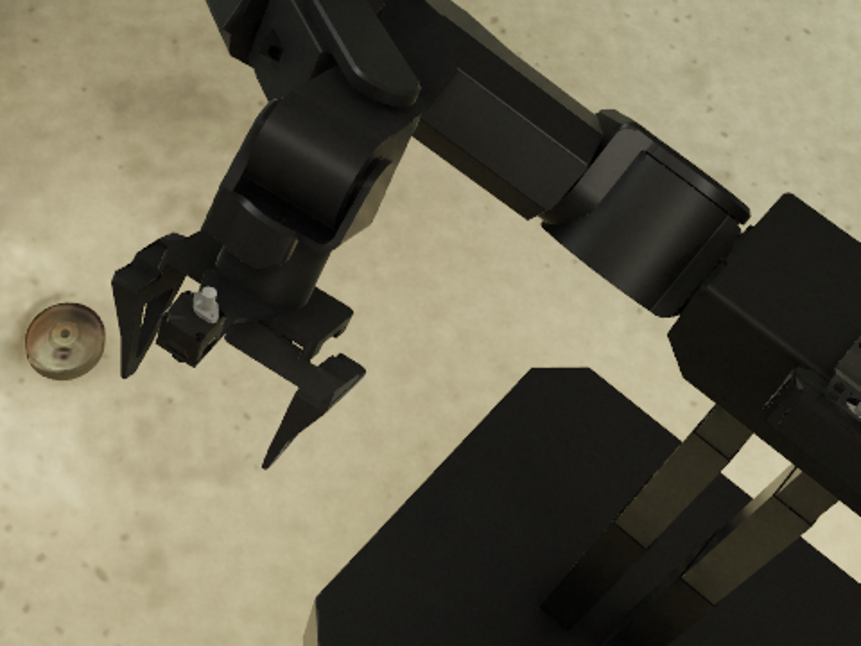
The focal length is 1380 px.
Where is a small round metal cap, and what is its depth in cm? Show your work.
Location: (52, 332)
Endpoints: (25, 340), (105, 340)
Span in pixels = 105 - 25 = 80 px
Real span ≈ 12.9 cm
Depth = focal length * real span / span in pixels = 1380 * 12.9 / 80 = 222.5 cm
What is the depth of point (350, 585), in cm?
187.7
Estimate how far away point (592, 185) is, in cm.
100.9
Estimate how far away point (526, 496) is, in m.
1.956
